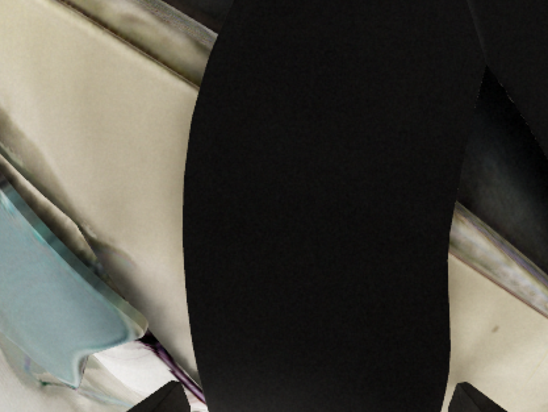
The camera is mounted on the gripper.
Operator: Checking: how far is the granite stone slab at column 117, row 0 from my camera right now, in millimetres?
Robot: Around 48 mm
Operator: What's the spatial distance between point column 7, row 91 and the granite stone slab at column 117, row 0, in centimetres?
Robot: Around 3.5 cm
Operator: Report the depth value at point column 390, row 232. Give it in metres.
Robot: Around 0.056 m
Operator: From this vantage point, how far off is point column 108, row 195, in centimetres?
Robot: Around 6.6 cm
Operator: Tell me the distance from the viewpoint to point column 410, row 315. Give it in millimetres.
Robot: Around 59 mm
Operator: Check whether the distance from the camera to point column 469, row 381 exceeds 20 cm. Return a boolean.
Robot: False
